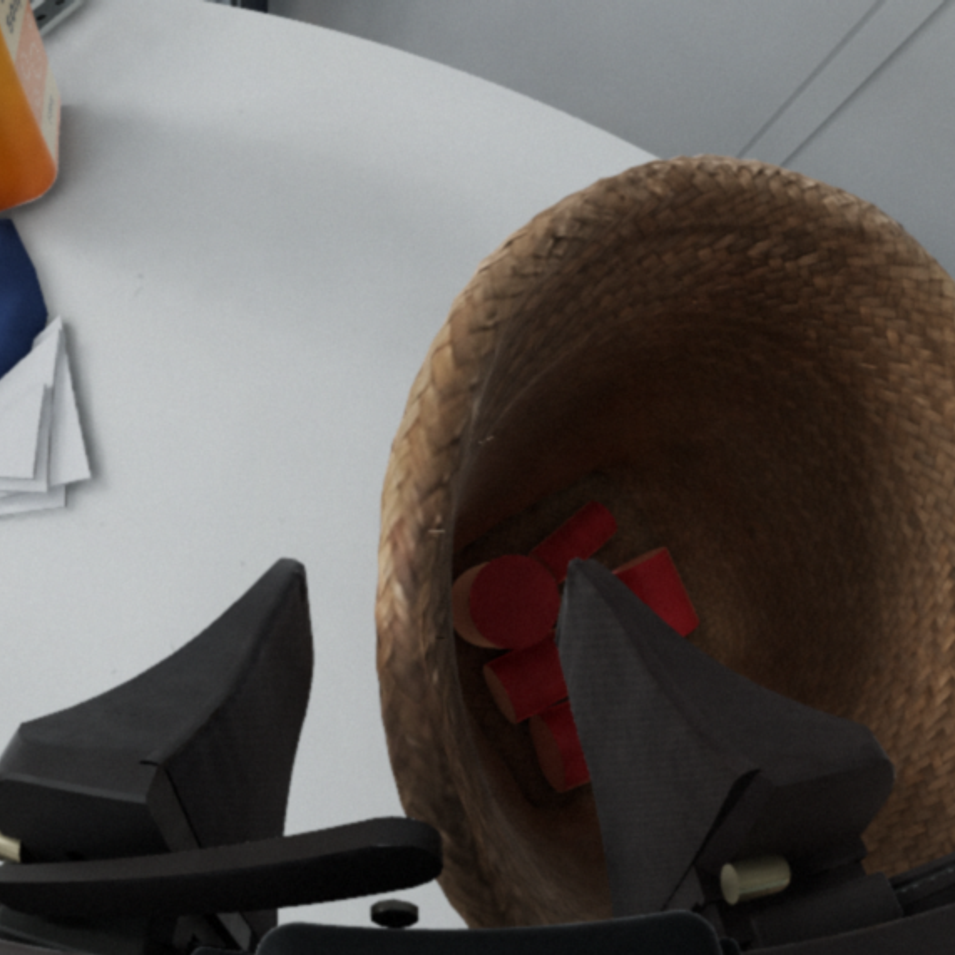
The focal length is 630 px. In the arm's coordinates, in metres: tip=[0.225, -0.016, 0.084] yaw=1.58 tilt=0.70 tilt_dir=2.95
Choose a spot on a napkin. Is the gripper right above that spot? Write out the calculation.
Napkin: at (4, 457)
Spot straight below the gripper: (430, 594)
Gap right in the image ≈ -0.208 m
Gap up in the image ≈ 0.075 m
Image right, in the arm's axes = (cos(yaw), sin(yaw)) = (cos(1.58), sin(1.58)) = (-0.009, 1.000)
Image up, in the arm's axes = (-sin(yaw), cos(yaw)) = (-1.000, -0.009)
Move = gap right · image right + gap up · image up = -0.208 · (-0.009, 1.000) + 0.075 · (-1.000, -0.009) = (-0.073, -0.209) m
New position = tip + move = (0.225, -0.016) + (-0.073, -0.209) = (0.152, -0.225) m
Length of the move = √((-0.073)² + (-0.209)²) = 0.221 m
Lined up (within 0.02 m)? 0.221 ≥ 0.02, so no
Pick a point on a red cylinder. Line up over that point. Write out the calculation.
Red cylinder: at (485, 599)
Spot straight below the gripper: (430, 594)
Gap right in the image ≈ 0.056 m
Gap up in the image ≈ 0.007 m
Image right, in the arm's axes = (cos(yaw), sin(yaw)) = (cos(1.58), sin(1.58)) = (-0.009, 1.000)
Image up, in the arm's axes = (-sin(yaw), cos(yaw)) = (-1.000, -0.009)
Move = gap right · image right + gap up · image up = 0.056 · (-0.009, 1.000) + 0.007 · (-1.000, -0.009) = (-0.008, 0.056) m
New position = tip + move = (0.225, -0.016) + (-0.008, 0.056) = (0.217, 0.040) m
Length of the move = √((-0.008)² + 0.056²) = 0.057 m
Lined up before the move (within 0.02 m)? 0.057 ≥ 0.02, so no
